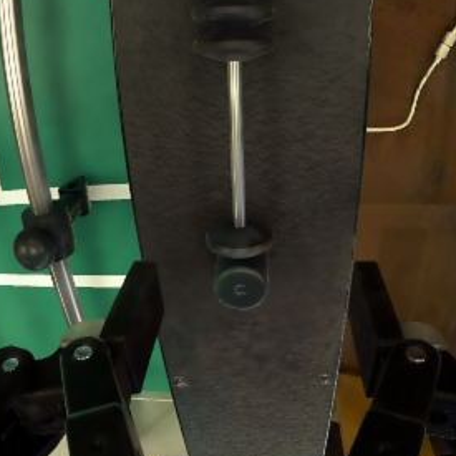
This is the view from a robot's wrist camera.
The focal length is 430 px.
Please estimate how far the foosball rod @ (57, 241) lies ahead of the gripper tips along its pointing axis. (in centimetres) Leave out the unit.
10
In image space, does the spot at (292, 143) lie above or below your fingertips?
above
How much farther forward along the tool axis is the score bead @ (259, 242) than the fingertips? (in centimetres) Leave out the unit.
5
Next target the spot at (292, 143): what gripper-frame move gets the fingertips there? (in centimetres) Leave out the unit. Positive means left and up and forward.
-2, 2, 8
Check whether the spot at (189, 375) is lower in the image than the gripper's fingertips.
yes
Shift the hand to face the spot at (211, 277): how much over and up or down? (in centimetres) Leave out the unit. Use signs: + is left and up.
3, -6
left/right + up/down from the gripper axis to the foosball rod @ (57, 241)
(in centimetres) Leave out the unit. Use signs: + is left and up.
13, -5
